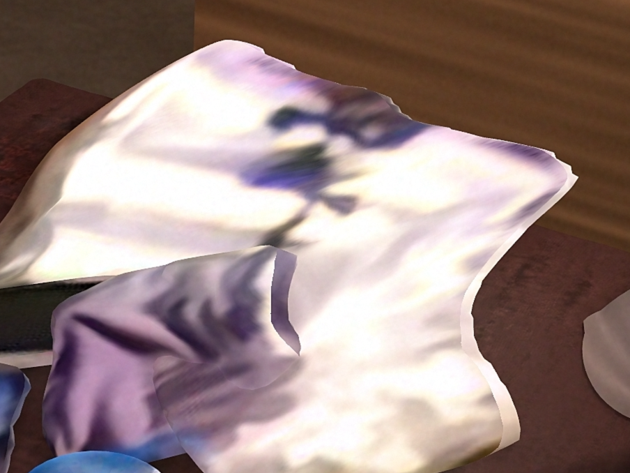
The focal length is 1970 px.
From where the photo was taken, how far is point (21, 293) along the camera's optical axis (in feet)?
3.842

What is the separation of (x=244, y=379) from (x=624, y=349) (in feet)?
0.878

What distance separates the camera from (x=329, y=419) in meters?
1.031

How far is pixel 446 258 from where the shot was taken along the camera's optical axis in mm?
1121

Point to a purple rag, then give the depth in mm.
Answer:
(249, 338), 1053 mm

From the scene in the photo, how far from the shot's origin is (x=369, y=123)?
1272mm

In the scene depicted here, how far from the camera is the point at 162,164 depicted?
4.049 feet

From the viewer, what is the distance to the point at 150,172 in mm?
1228

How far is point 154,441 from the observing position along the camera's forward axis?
105.0cm

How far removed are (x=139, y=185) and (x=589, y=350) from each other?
29.4 centimetres

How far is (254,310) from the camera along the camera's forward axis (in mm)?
1058

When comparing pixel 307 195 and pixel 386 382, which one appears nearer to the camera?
pixel 386 382

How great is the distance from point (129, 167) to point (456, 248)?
22.7 cm

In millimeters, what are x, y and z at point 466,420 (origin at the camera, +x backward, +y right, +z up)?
(-1025, 79, -96)

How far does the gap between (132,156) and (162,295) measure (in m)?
0.175

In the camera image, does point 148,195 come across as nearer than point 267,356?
No

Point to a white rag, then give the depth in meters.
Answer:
[297, 181], 1.220 meters

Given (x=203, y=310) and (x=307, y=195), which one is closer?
(x=203, y=310)

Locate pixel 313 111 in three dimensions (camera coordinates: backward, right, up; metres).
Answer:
(-1.278, -0.001, 0.081)
